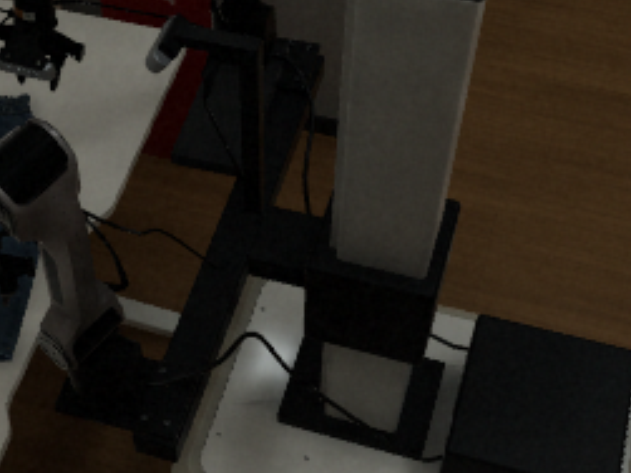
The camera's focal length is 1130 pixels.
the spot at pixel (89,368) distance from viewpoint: 4.4 feet
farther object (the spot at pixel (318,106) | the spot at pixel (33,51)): the spot at pixel (318,106)
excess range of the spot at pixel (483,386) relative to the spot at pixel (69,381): 1.1 feet
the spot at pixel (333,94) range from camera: 8.9 feet
